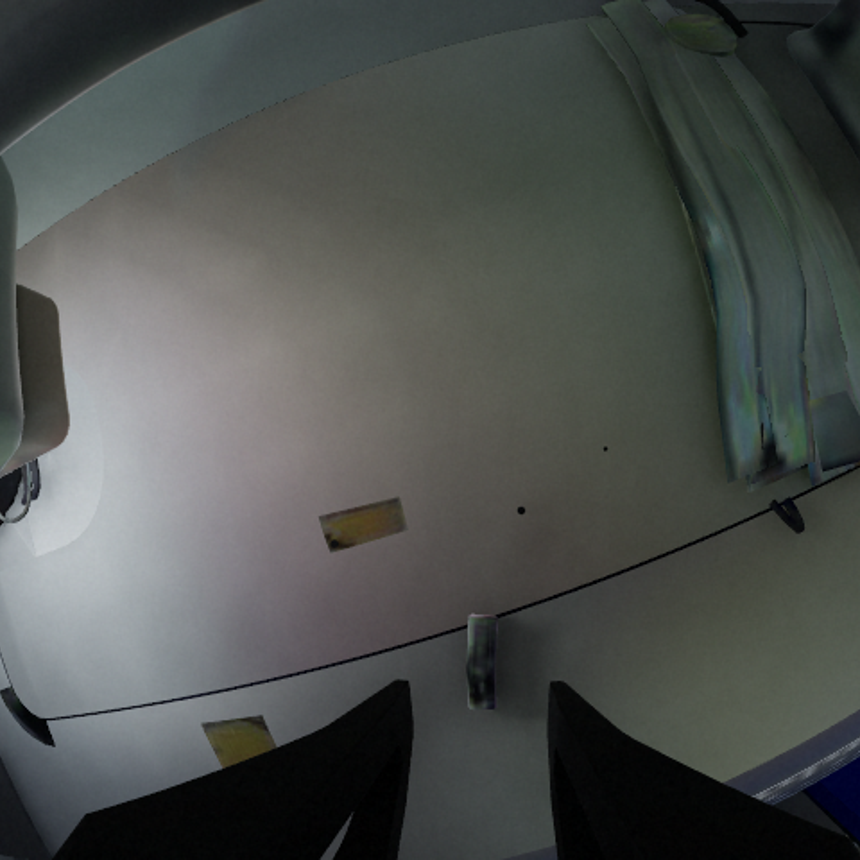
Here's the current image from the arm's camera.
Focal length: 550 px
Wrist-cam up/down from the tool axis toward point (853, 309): Up.
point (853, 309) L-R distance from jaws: 10.7 centimetres right.
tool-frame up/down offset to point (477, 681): 1.4 centimetres down.
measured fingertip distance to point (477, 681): 3.0 centimetres.
